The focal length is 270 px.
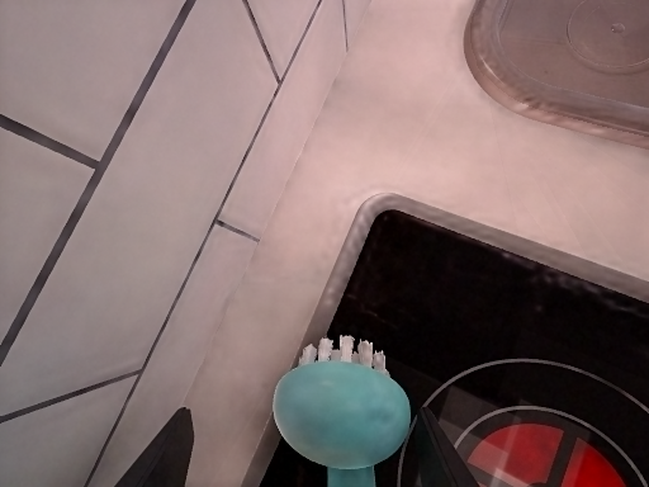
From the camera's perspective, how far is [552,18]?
0.183 meters

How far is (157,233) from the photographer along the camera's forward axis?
0.067 meters

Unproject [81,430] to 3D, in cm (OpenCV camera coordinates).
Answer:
(-6.2, 4.8, 6.9)

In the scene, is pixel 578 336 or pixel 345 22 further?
pixel 345 22

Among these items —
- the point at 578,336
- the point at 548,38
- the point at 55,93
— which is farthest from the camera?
the point at 548,38

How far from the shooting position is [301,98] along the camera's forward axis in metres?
0.107

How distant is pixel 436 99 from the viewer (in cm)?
11.9

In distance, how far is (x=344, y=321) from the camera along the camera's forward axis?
105 millimetres

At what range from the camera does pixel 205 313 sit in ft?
0.338

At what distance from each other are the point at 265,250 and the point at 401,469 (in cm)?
9.5

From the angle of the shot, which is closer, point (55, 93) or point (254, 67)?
point (55, 93)

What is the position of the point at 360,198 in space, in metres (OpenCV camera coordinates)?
(0.016, -0.019, 0.117)

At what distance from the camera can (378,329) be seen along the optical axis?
102 millimetres

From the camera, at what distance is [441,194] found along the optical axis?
0.366 feet

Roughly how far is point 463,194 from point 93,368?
0.429 ft

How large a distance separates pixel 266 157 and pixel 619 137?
0.134 meters

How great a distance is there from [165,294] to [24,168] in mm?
46

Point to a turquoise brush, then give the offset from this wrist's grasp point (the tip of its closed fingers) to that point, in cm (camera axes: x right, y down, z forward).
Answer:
(335, 416), offset (0.8, -0.9, -1.1)
